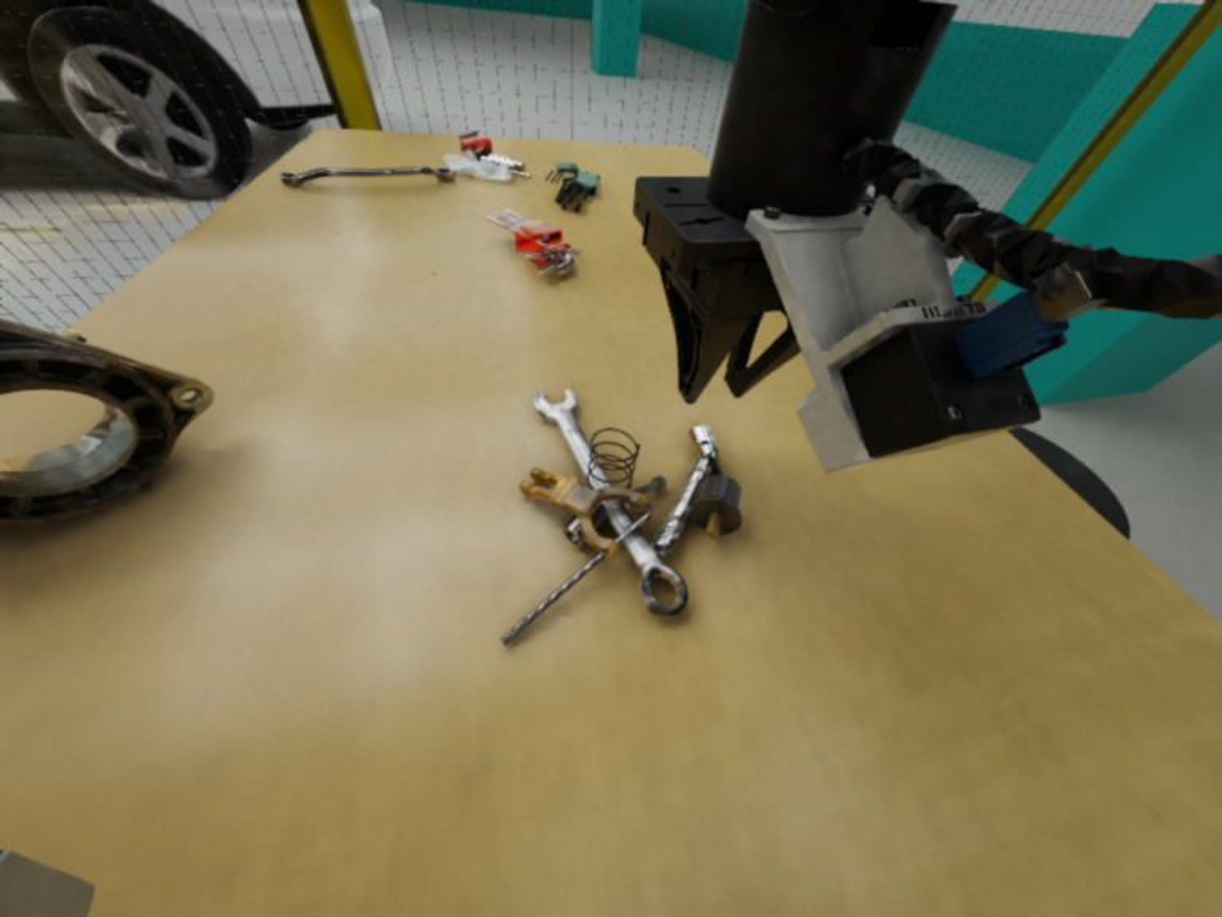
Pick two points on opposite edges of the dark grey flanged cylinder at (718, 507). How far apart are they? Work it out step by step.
True size ≈ 2.6 cm
Edges: (690, 507), (739, 507)
Size in pixels = 739 - 690 = 49 px
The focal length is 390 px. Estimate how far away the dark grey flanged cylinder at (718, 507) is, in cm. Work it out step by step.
Distance from the camera = focal length × true size / size in pixels = 390 × 2.6 / 49 = 20.7 cm
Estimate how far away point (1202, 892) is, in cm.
14.3
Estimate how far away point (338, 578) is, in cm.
19.1
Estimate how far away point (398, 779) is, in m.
0.146
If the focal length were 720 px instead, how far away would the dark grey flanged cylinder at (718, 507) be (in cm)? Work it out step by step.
Distance from the camera = focal length × true size / size in pixels = 720 × 2.6 / 49 = 38.2 cm
